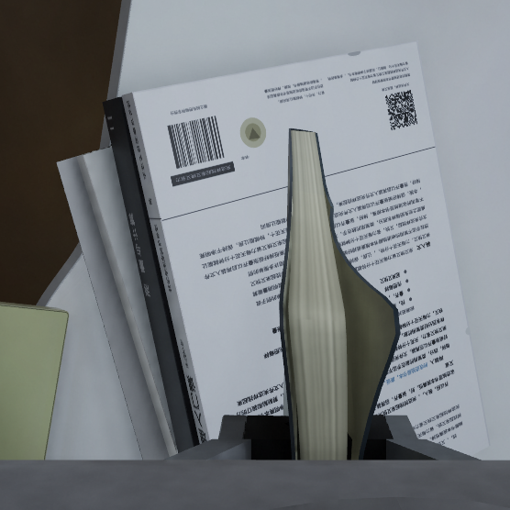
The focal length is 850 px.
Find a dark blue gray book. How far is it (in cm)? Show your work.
Position in the image: (339, 331)
Edge pixels: (279, 294), (382, 294)
Apparent span = 382 − 279 = 103 px
Real span ≈ 2.0 cm
Distance from the camera = focal length × real span ÷ apparent span = 850 × 2.0 ÷ 103 = 16.5 cm
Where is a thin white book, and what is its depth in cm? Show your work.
Position in the image: (127, 339)
Edge pixels: (100, 313), (144, 300)
Apparent span = √((144 − 100)² + (313 − 300)²) = 46 px
Real span ≈ 2.5 cm
Distance from the camera = focal length × real span ÷ apparent span = 850 × 2.5 ÷ 46 = 46.2 cm
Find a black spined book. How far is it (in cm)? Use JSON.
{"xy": [163, 333], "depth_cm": 44.4}
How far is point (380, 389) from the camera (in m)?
0.154
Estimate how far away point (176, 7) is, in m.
0.478
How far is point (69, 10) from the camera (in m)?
1.164
